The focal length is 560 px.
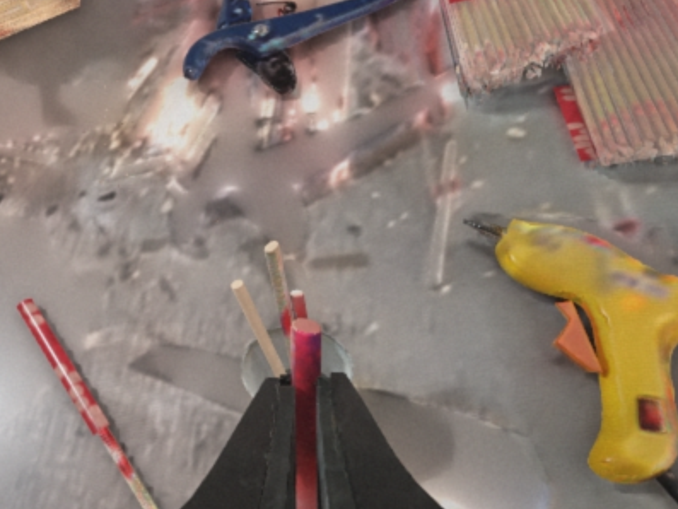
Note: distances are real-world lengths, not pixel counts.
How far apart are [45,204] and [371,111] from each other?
209 millimetres

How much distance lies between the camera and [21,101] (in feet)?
1.208

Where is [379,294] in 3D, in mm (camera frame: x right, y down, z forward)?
(22, 22, 303)

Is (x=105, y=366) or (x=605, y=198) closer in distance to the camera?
(x=105, y=366)

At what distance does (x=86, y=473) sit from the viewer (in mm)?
253

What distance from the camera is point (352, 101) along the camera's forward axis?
37.5 cm

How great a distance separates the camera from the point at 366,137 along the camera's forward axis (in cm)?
35.9

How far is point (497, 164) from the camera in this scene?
351 millimetres

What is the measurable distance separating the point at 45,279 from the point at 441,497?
232 mm

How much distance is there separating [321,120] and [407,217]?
9.1 cm

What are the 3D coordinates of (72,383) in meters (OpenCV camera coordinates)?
(-0.128, 0.062, 0.268)

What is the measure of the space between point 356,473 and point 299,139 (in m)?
0.311

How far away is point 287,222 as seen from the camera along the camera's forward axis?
32.5 cm

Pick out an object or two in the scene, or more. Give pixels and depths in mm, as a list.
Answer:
- yellow hot glue gun (615, 298): 280 mm
- thin stick (69, 371): 271 mm

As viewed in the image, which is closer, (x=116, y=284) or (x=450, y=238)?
(x=116, y=284)

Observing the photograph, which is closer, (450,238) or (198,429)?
(198,429)

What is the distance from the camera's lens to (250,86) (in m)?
0.380

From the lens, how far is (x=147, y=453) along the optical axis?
258 mm
